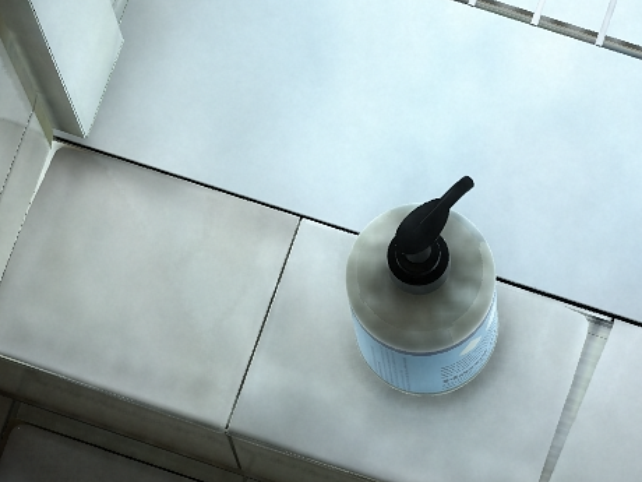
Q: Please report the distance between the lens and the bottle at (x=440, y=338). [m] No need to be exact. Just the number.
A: 1.5
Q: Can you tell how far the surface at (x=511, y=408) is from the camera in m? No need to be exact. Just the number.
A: 1.6
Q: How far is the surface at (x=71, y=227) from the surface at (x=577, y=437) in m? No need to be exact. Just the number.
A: 0.3
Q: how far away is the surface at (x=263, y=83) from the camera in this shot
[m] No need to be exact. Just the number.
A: 1.7
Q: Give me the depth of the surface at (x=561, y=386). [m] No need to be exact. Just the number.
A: 1.6
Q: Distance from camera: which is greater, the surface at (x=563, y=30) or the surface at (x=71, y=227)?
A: surface at (x=71, y=227)
